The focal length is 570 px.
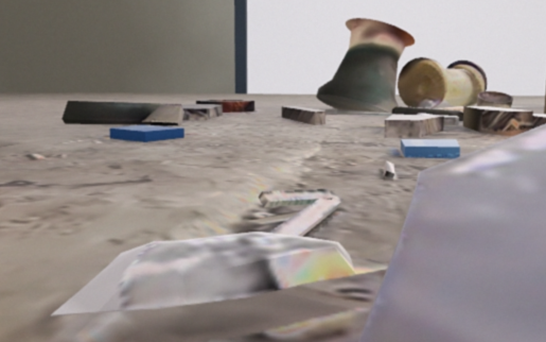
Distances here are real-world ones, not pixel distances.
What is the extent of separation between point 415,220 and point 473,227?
1.4 centimetres

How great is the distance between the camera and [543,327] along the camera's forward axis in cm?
10.0

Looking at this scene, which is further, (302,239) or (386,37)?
(386,37)

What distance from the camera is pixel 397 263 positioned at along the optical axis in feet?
0.400

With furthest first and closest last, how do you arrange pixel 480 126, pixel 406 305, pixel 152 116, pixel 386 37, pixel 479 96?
pixel 386 37, pixel 479 96, pixel 152 116, pixel 480 126, pixel 406 305

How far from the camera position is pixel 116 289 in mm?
125

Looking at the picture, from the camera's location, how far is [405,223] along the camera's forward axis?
0.133 meters

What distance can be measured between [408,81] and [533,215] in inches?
47.87

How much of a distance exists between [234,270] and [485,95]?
888 mm

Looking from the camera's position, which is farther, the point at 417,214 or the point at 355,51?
the point at 355,51

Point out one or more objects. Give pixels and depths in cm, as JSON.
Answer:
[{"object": "flat blue block", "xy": [136, 136], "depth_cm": 60.7}, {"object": "dark green vase", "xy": [374, 58], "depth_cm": 120.5}, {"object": "whitish flat scrap", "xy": [175, 275], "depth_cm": 12.8}, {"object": "pale bent strip", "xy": [289, 226], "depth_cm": 21.9}]

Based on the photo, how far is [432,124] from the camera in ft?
2.246

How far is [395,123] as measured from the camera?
2.097 ft

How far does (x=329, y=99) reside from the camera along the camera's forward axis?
1257 mm

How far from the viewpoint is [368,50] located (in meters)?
1.212

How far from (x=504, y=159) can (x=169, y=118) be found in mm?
704

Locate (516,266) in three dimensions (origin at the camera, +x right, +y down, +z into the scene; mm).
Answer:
(49, 19, 112)

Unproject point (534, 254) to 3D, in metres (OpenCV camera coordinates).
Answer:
(0.053, 0.017, 0.113)
